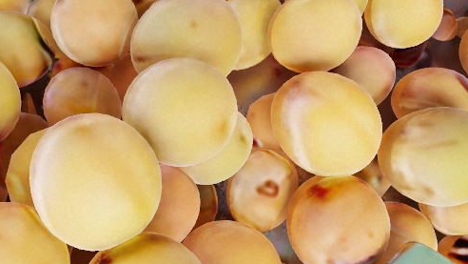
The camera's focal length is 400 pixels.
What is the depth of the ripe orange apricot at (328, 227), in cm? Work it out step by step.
True size ≈ 4.0 cm
Opposite edges: (287, 227), (390, 227)
Apparent size = 390 - 287 = 103 px
Distance = focal length * true size / apparent size = 400 * 4.0 / 103 = 15.5 cm
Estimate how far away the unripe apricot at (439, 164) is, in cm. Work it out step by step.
True size ≈ 4.0 cm
Opposite edges: (439, 106), (439, 205)
Apparent size = 205 - 106 = 99 px
Distance = focal length * true size / apparent size = 400 * 4.0 / 99 = 16.2 cm
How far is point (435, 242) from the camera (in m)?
0.180
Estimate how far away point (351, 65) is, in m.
0.190
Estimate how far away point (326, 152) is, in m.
0.158
